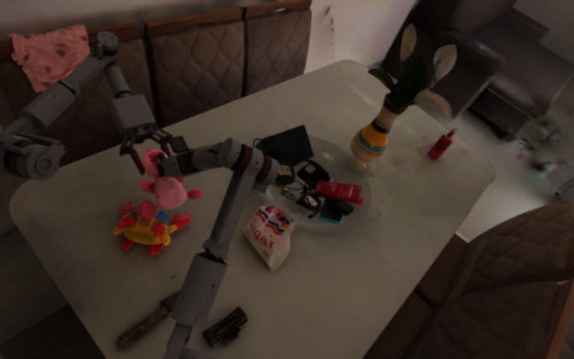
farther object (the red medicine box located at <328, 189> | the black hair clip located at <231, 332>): The red medicine box
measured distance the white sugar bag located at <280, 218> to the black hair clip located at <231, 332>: 29.6 cm
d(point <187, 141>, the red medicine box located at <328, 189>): 48.3 cm
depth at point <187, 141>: 119.0 cm
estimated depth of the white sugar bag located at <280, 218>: 94.9 cm
